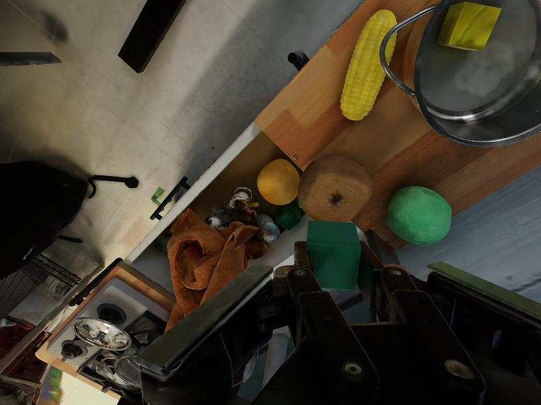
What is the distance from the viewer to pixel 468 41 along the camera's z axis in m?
0.219

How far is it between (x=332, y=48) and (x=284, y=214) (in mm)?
248

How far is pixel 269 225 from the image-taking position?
0.453m

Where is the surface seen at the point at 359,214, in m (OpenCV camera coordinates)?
(0.113, 0.015, 0.348)

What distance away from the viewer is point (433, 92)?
267mm

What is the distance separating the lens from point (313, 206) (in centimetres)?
28.6

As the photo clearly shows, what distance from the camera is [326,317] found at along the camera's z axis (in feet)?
0.282

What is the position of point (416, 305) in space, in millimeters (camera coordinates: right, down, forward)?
(49, 34, 91)

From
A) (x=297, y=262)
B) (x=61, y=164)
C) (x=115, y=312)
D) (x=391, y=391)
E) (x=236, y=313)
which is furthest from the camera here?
(x=61, y=164)

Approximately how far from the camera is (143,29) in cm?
77.9

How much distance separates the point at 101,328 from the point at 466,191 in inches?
22.39

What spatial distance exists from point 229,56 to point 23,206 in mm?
725

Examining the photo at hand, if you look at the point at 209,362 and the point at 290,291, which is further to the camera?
the point at 290,291

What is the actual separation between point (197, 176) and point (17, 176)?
519 mm

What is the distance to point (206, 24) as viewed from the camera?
0.779 metres

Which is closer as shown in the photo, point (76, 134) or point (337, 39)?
point (337, 39)

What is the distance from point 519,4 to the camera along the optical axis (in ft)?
0.738
